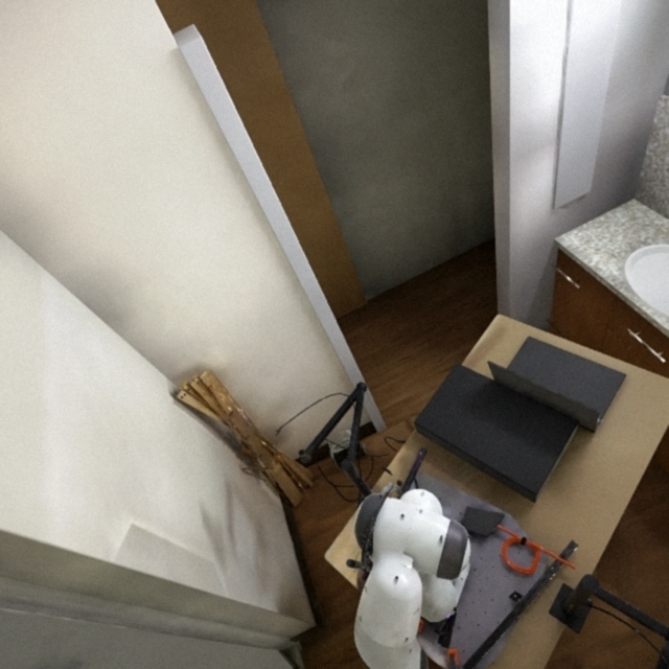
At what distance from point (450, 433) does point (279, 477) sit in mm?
1054

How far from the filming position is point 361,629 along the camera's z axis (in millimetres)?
785

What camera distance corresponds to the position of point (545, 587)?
1.322m

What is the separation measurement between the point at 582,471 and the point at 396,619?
1.015 meters

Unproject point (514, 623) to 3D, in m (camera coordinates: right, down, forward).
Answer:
(0.514, 0.824, 1.285)

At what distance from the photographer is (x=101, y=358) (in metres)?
1.365

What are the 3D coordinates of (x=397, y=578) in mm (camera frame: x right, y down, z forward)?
(109, 419, 773)

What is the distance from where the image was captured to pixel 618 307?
1840 millimetres

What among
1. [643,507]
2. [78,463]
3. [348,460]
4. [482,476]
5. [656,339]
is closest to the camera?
[78,463]

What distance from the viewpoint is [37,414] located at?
98.8 centimetres

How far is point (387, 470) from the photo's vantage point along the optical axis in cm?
162.0

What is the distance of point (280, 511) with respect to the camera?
7.632 ft

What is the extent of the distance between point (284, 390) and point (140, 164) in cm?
116.4

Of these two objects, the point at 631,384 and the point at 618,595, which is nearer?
the point at 631,384

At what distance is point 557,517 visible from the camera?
1419 mm

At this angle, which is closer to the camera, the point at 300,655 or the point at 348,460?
the point at 348,460

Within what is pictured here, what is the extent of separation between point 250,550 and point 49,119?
5.019ft

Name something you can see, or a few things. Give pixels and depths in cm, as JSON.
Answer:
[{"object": "dark grey box", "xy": [556, 385], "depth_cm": 165.1}, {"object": "black angular block", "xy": [481, 523], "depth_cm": 143.3}]
